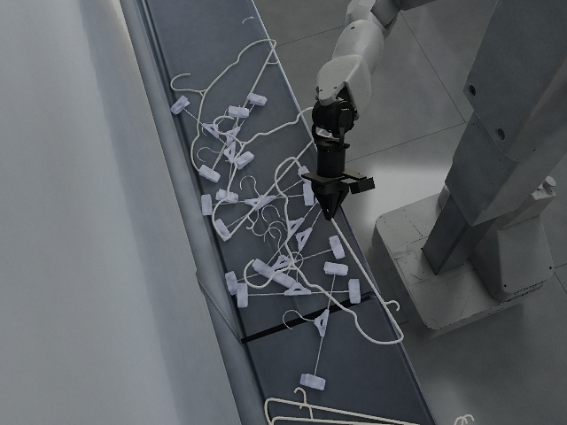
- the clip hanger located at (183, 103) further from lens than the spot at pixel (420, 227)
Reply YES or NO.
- NO
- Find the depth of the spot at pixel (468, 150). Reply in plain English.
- In camera coordinates, the spot at pixel (468, 150) has a depth of 4.6 feet.
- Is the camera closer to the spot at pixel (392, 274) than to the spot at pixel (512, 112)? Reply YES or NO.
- NO
